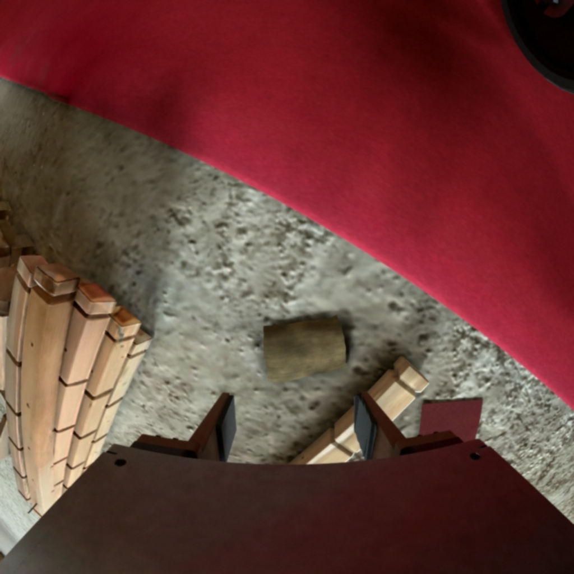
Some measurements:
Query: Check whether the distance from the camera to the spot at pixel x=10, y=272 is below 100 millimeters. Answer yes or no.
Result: No
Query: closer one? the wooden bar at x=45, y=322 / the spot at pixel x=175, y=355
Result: The wooden bar at x=45, y=322
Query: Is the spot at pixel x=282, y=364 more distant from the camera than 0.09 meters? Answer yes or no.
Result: Yes
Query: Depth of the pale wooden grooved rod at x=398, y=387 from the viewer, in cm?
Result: 19.2 centimeters
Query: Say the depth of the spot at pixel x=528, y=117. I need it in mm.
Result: 174 millimeters
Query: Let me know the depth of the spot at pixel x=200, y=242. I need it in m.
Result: 0.230 meters
